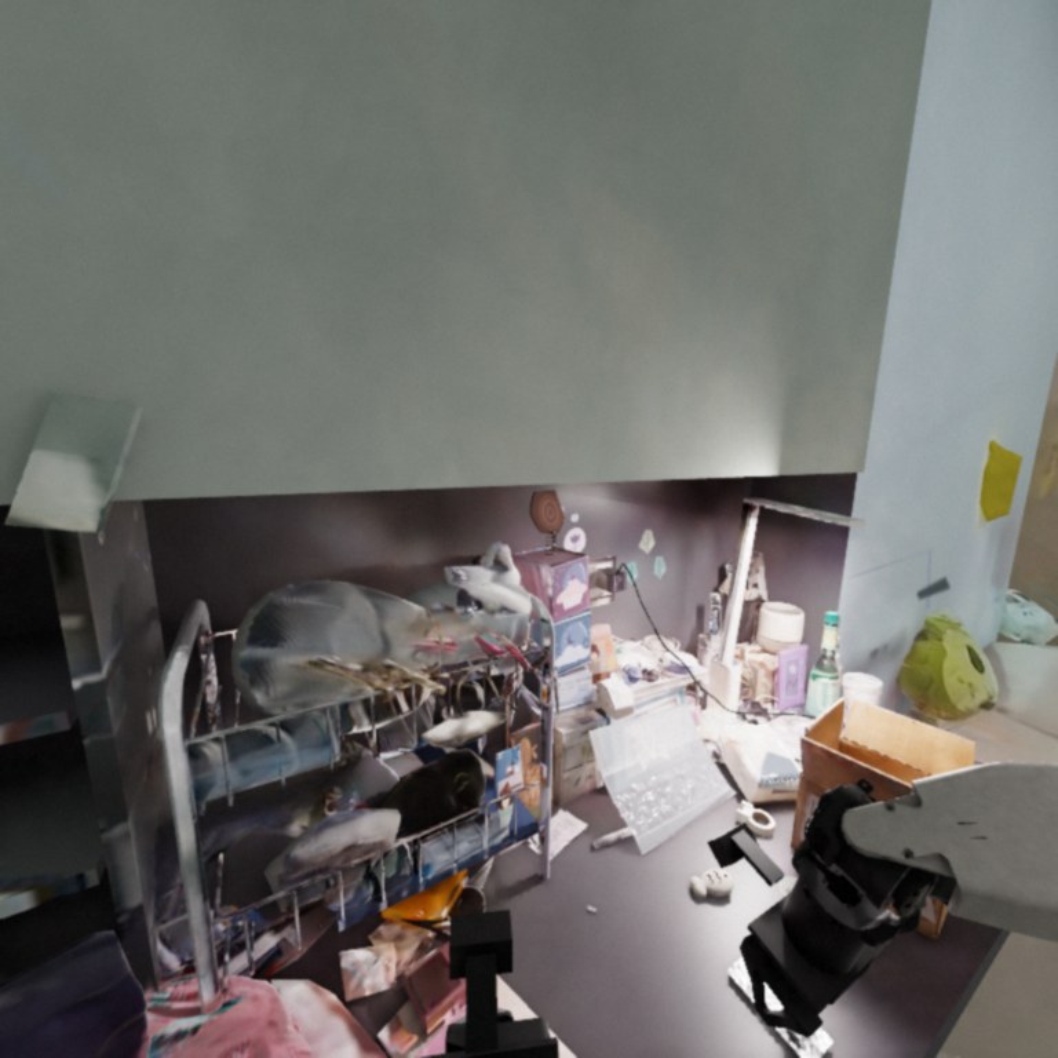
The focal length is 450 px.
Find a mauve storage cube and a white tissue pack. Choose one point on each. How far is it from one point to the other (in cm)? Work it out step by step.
Mauve storage cube: pixel (544, 571), depth ≈ 67.1 cm
White tissue pack: pixel (763, 748), depth ≈ 75.3 cm
Offset in the image plane ≈ 47.8 cm
Depth offset = 75.3 - 67.1 = 8.2 cm
Straight-line distance = sqrt(offset in the image plane^2 + depth offset^2) = sqrt(47.8^2 + 8.2^2) = 48.5 cm
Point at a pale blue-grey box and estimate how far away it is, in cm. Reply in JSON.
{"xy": [582, 689], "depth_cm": 71.5}
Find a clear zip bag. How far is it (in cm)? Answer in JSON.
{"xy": [674, 781], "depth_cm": 72.0}
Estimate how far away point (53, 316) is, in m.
0.302
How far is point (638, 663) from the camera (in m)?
0.829
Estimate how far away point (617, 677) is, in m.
0.746
